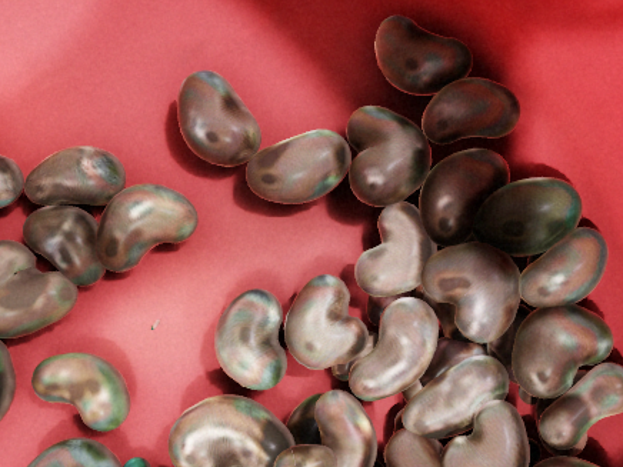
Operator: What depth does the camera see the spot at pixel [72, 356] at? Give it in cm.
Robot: roughly 25.1 cm
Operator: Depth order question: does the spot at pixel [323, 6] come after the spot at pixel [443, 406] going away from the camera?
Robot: yes
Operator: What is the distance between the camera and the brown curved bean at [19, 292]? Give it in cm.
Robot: roughly 25.0 cm
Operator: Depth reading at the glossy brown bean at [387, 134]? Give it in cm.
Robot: roughly 24.3 cm
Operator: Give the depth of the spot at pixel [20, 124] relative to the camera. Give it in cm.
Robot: roughly 27.9 cm
